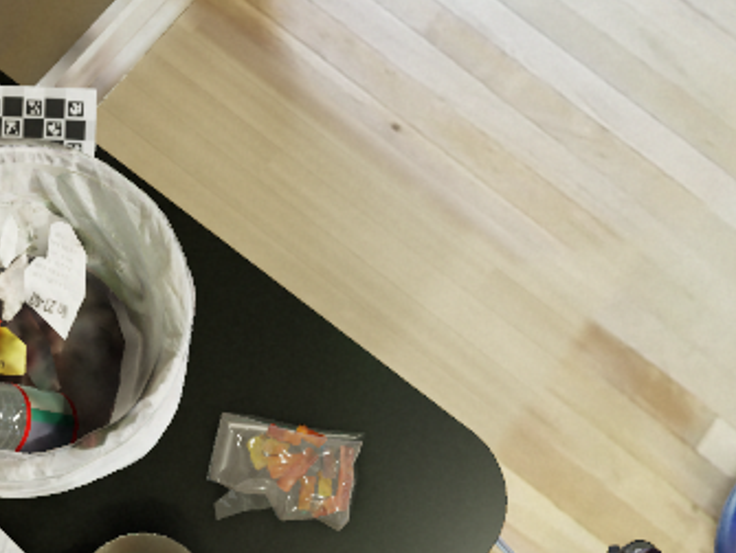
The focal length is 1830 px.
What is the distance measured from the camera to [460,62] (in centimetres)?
269.5

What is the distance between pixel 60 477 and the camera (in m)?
1.458

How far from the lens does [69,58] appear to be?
2.466m

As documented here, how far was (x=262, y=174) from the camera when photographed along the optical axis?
8.509ft

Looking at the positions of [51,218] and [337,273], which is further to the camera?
[337,273]

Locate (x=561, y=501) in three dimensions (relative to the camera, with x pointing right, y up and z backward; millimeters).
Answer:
(263, -307, -2523)

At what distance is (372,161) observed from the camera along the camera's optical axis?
2626mm

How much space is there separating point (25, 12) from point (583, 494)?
3.280 feet

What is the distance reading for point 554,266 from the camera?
103.29 inches

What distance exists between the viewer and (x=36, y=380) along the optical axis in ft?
4.998

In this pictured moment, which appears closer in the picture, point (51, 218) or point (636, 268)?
point (51, 218)

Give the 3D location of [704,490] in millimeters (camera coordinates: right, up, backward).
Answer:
(464, -295, -2560)

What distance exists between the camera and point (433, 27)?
270.6 cm

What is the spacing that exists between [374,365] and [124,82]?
3.188ft

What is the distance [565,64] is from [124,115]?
2.167 feet

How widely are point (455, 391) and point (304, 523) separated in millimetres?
850

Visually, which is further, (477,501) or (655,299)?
(655,299)
